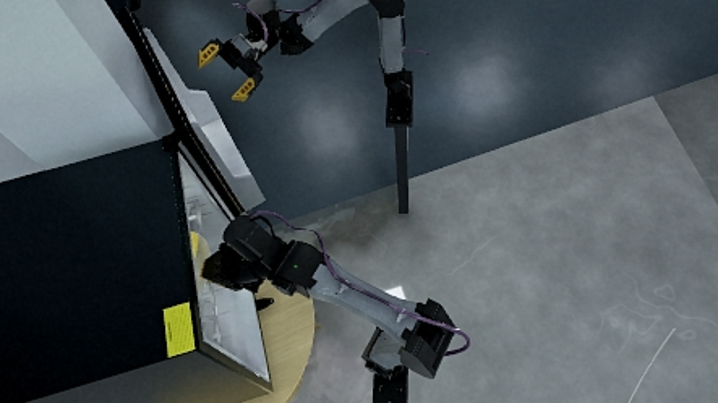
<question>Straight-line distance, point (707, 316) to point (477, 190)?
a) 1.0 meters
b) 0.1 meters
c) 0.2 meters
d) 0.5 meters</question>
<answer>a) 1.0 meters</answer>
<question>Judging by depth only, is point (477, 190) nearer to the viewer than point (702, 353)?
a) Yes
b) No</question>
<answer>b) No</answer>
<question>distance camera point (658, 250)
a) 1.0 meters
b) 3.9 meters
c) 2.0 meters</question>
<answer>c) 2.0 meters</answer>
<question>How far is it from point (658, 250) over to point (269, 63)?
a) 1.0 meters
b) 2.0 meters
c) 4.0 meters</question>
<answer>b) 2.0 meters</answer>
